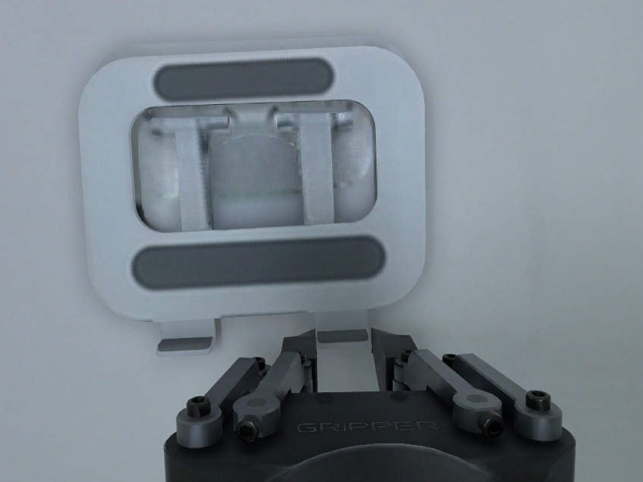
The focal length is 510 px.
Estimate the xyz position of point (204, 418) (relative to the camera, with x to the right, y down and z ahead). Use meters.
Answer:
(-0.026, 0.039, 0.113)

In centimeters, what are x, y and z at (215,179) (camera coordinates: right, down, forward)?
(-4.9, -2.9, 23.5)

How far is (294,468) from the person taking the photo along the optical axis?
9.3 centimetres

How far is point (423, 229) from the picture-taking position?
0.231 metres

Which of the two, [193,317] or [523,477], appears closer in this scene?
[523,477]

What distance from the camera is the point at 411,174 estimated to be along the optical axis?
0.746 ft

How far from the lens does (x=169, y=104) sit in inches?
8.66

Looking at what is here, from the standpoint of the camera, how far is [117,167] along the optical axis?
0.730ft

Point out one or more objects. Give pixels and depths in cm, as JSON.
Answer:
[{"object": "white tablet stand", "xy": [275, 154], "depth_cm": 23.4}]

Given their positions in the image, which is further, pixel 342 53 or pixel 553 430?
pixel 342 53

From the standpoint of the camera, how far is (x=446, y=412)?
128 mm

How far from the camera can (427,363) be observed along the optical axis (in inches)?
5.68

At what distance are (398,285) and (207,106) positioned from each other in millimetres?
120

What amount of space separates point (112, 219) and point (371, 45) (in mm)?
141

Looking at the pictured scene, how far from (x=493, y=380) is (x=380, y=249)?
106 mm

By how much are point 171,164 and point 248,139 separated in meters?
0.038

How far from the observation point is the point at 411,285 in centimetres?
23.4

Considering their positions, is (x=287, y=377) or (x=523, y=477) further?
(x=287, y=377)
